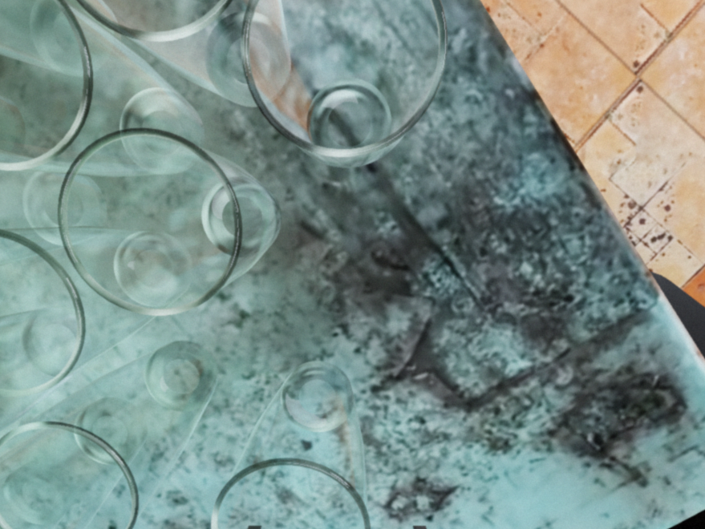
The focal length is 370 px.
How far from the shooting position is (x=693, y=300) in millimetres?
517

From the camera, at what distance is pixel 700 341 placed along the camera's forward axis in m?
0.525

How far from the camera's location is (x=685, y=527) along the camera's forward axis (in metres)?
0.507

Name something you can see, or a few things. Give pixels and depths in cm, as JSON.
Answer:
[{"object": "clear glass container", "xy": [129, 179], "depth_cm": 14.6}]

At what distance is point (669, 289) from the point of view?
1.688 feet

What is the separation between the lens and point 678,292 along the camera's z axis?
1.690ft

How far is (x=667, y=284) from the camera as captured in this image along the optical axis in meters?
0.513

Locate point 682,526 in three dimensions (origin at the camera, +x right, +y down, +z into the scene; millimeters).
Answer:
(445, 358, 507)

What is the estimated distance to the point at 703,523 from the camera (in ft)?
1.659

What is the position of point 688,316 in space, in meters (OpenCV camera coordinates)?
(0.456, 0.072, 0.520)

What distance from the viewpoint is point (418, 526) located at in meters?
0.105
